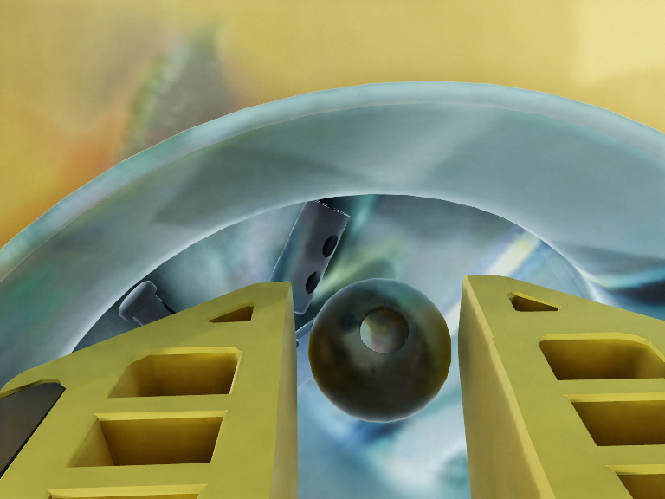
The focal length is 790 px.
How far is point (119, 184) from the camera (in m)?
0.076
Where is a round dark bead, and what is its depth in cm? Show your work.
Pixel: (396, 366)
Opposite edges: (379, 278), (379, 422)
Size in pixels = 422 − 278 = 144 px
Actual size ≈ 1.8 cm
Depth = focal length × actual size ÷ size in pixels = 790 × 1.8 ÷ 144 = 9.9 cm
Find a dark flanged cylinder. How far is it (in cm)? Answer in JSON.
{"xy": [132, 306], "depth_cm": 12.5}
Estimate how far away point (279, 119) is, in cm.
7.8
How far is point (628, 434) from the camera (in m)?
0.069
